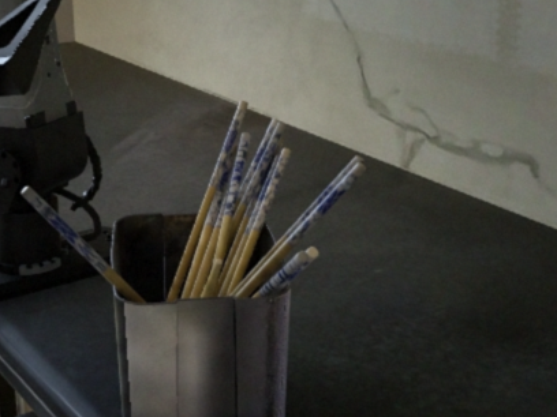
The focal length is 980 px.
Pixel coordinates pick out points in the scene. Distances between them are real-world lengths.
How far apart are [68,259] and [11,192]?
0.340 ft

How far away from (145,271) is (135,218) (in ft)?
0.144

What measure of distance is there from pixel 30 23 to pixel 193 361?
9.36 inches

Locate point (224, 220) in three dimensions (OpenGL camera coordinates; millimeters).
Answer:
(-40, -9, -715)

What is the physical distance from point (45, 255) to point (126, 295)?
0.957ft

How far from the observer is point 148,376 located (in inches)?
23.89

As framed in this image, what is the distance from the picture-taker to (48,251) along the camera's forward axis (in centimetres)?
87.4

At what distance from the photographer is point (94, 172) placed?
0.956 meters

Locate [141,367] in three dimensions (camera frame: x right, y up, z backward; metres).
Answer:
(-0.085, -0.099, -0.604)

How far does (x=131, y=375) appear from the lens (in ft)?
1.998

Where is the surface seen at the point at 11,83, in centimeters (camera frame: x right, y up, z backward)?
(-12.9, 6.0, -46.8)

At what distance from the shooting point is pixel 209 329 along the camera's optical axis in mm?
605

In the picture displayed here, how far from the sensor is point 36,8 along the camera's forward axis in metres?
0.501

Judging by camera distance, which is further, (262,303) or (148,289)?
(148,289)

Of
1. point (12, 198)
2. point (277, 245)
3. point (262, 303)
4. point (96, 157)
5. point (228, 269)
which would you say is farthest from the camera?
point (96, 157)

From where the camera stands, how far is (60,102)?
0.833 m

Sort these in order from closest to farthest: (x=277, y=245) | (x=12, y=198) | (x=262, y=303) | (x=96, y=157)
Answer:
(x=262, y=303) → (x=277, y=245) → (x=12, y=198) → (x=96, y=157)

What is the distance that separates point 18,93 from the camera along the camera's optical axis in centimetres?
47.1

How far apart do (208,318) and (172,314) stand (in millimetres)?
23

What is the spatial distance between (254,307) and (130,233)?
163 mm

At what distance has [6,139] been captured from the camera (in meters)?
0.818

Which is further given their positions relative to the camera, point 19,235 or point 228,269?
point 19,235

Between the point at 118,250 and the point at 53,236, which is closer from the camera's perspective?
the point at 118,250
